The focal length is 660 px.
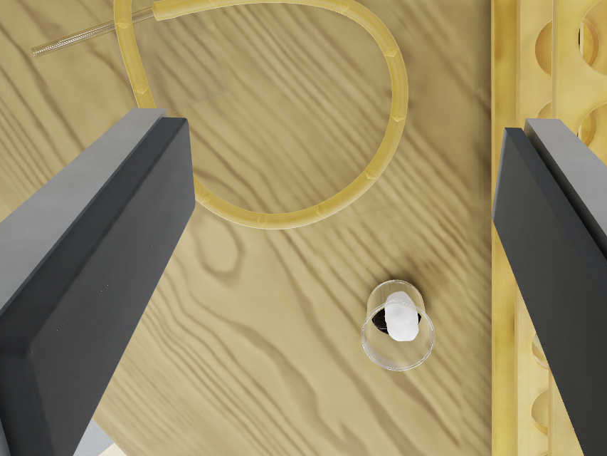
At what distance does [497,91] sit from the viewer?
34.1 centimetres

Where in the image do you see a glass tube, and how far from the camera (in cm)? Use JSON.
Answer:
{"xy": [104, 29], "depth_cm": 37.0}

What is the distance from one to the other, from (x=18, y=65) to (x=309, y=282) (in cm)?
21.0

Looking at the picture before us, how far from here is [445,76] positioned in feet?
1.192

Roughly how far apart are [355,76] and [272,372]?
0.185m

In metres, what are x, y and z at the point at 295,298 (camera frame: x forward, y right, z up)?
(0.400, -0.005, -0.042)

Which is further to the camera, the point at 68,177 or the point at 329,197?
the point at 329,197

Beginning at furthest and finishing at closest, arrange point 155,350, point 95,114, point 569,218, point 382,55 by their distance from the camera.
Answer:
point 155,350 → point 95,114 → point 382,55 → point 569,218

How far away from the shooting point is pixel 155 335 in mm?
415

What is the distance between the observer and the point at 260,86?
37.6 centimetres

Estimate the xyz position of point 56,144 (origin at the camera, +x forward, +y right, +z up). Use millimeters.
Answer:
(396, -145, 49)

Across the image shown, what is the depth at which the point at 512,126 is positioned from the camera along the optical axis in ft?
1.126

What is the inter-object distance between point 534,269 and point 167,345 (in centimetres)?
37.4

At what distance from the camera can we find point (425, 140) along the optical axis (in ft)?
1.220

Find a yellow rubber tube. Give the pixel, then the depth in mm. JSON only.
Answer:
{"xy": [392, 57], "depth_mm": 354}

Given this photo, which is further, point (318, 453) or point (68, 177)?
point (318, 453)

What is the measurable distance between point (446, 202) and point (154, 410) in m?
0.225

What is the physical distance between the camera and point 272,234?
1.290ft

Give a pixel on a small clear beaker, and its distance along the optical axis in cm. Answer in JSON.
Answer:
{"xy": [403, 291], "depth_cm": 36.7}

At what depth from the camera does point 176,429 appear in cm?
42.8
